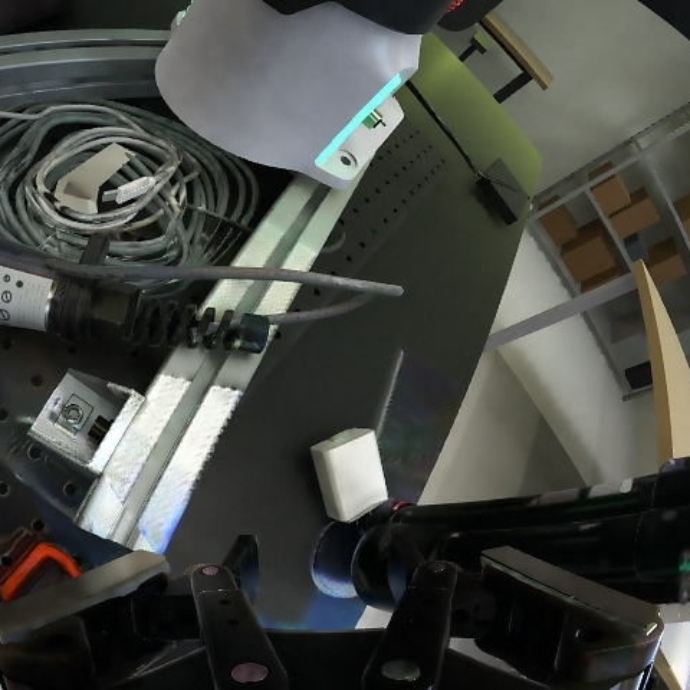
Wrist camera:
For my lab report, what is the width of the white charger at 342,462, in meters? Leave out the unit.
0.040
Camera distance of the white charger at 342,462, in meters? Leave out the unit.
0.237
